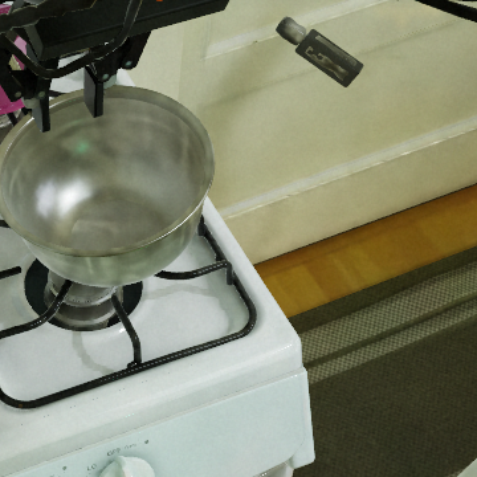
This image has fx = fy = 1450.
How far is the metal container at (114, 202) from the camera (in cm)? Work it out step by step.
True span: about 17.3 cm
Opposite edges: (33, 254), (182, 104)
Span in the image = sqrt((182 - 33)^2 + (254 - 104)^2) = 211 px
Depth = focal length * true span / span in the image = 1450 * 17.3 / 211 = 118.9 cm
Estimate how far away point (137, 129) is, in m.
1.219
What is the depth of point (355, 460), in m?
2.189
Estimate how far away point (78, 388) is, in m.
1.147
